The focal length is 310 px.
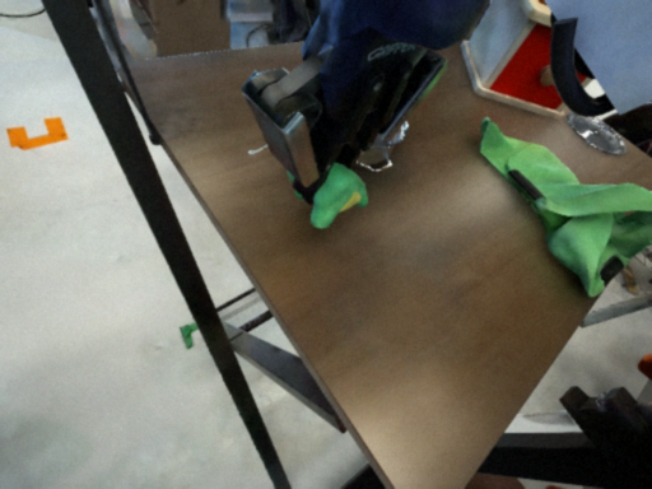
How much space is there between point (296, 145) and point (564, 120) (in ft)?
1.760

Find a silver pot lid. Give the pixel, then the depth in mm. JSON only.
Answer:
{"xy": [614, 147], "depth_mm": 473}

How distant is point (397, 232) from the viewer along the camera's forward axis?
0.279m

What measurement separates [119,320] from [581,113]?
0.995m

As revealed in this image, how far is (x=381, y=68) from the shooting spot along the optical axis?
0.505ft

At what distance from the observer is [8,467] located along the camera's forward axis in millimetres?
638

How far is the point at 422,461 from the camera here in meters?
0.188

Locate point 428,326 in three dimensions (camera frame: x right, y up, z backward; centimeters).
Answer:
(7.8, -6.3, -23.7)

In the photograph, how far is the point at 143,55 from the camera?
137.7 centimetres

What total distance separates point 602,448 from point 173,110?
0.459 meters

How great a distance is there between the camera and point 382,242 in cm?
26.9

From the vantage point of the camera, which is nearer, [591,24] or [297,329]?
[591,24]

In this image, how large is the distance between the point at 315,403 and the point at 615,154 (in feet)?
1.804

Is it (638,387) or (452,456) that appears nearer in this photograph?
(452,456)

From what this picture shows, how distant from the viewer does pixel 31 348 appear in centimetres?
74.7

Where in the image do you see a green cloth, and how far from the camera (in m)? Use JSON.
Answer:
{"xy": [601, 218], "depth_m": 0.294}

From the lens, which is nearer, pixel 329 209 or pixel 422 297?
pixel 329 209

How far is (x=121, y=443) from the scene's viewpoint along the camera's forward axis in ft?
2.299

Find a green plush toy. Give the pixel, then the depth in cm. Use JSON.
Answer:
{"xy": [350, 191], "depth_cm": 21.7}

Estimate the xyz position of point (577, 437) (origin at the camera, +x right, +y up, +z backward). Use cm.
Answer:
(31.8, -24.4, -39.4)
